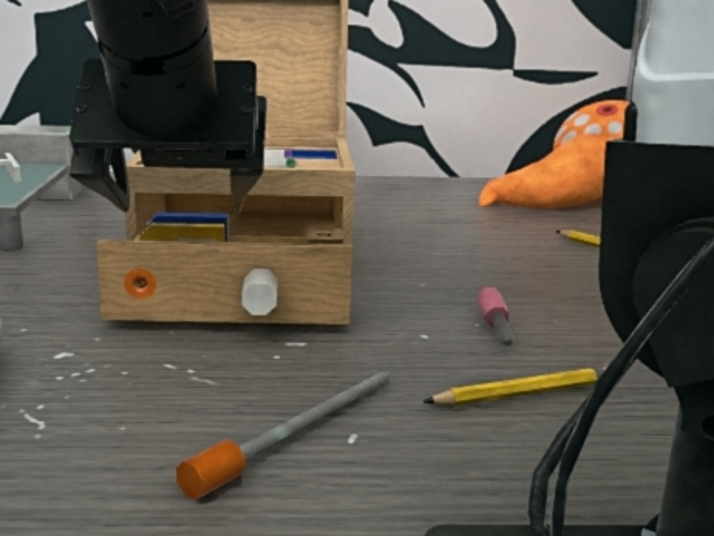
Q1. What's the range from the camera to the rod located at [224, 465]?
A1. approx. 34.6cm

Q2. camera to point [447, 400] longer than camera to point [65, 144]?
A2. no

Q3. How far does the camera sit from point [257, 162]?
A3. approx. 45.8cm

